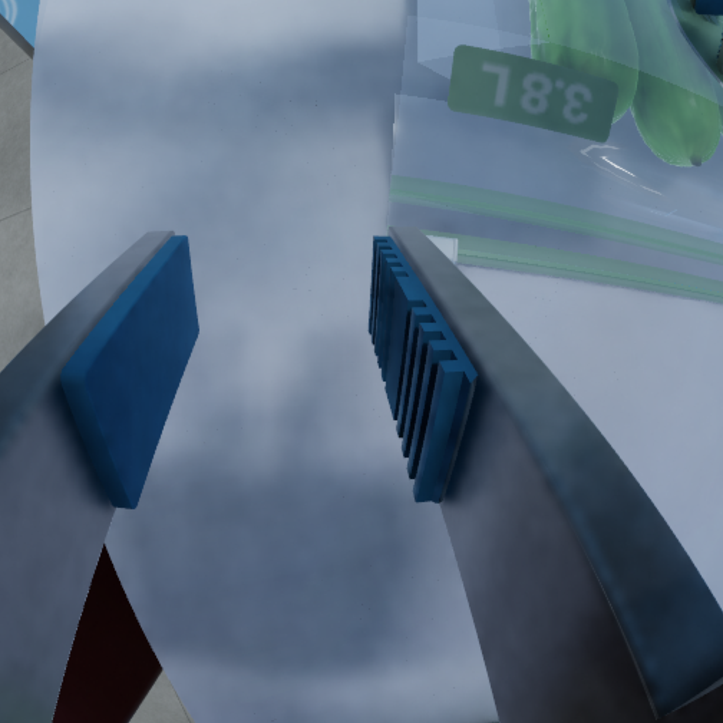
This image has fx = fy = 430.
[request] How far away from the viewer does pixel (x=530, y=294) sit, in centimetres? Tell me briefly.
[reply] Roughly 16.6 cm from the viewpoint.
[request] quick q: pixel (x=175, y=491) under 30 cm from the cam?
[reply] yes
[request] What is the true 3D distance from pixel (x=669, y=459) to pixel (x=175, y=491), in centimetres? Answer in a sentence.
[reply] My estimate is 22.2 cm.
[request] How far would I have to move to get from pixel (x=359, y=613) to pixel (x=139, y=507) in a straight line, in centimetres? Answer in a sentence.
[reply] I'd say 10.3 cm.
[request] What's the camera depth reading for pixel (x=284, y=190), in centimetres? Tell me briefly.
[reply] About 16.2 cm.
[request] Give me the range from the camera to pixel (x=669, y=459). In centimetres, please. Tell me briefly.
[reply] Looks like 17.0 cm.
[request] Find the distance between pixel (x=312, y=653) and the camera. In centimetres, please. Answer in a sentence.
[reply] The depth is 16.5 cm.
